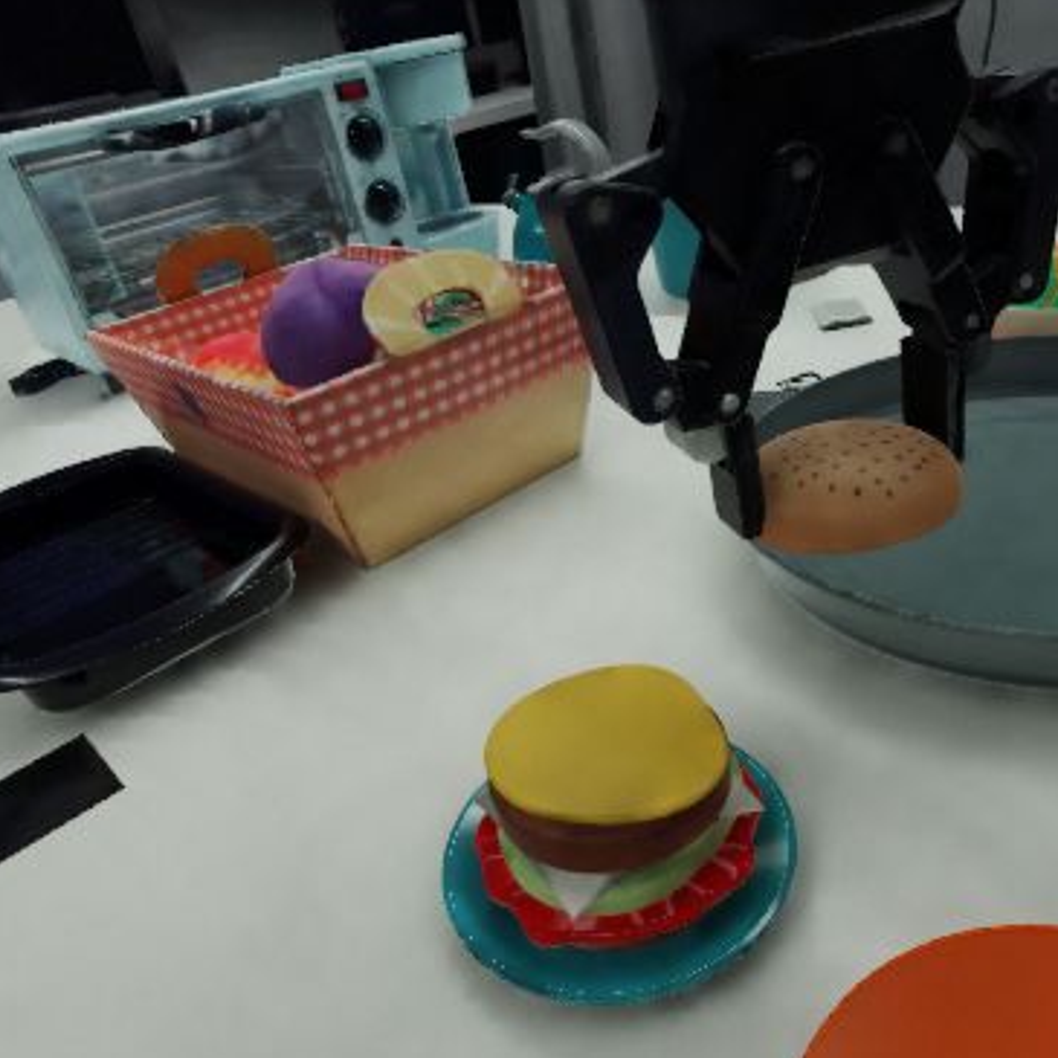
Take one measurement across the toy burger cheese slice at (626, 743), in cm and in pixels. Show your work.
True size ≈ 6.6 cm
Opposite edges: (486, 743), (727, 743)
Size in pixels = 727 - 486 = 241 px
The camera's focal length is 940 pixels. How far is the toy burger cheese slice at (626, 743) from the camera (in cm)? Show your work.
Distance from the camera = focal length * true size / size in pixels = 940 * 6.6 / 241 = 25.7 cm
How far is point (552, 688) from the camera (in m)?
0.273
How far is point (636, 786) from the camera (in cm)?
22.9
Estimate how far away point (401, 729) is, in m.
0.343
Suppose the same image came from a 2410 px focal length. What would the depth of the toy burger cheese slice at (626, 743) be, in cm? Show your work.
Distance from the camera = focal length * true size / size in pixels = 2410 * 6.6 / 241 = 66.0 cm
